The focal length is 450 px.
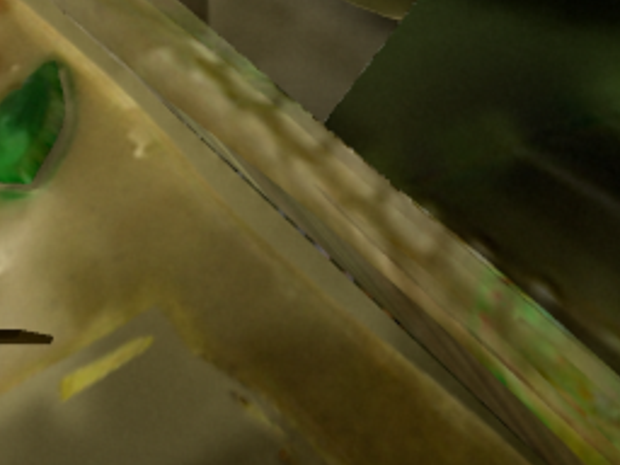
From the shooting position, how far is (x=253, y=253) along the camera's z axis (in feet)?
0.411

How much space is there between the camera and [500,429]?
0.315 feet

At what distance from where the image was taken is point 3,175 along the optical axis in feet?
0.478

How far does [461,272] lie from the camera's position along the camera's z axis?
0.194 feet

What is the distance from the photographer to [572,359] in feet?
0.171

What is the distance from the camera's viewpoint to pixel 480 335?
2.19 inches

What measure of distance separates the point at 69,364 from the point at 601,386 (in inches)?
4.68

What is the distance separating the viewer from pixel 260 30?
0.491 feet

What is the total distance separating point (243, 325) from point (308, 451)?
0.111 feet

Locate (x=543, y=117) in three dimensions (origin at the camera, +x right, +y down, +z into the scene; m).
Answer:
(0.043, -0.021, 0.075)

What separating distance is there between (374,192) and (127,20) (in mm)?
53

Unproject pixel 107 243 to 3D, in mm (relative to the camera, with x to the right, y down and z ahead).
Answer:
(-51, 3, 135)

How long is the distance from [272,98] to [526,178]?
0.045 metres

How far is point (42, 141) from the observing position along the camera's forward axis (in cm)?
14.7
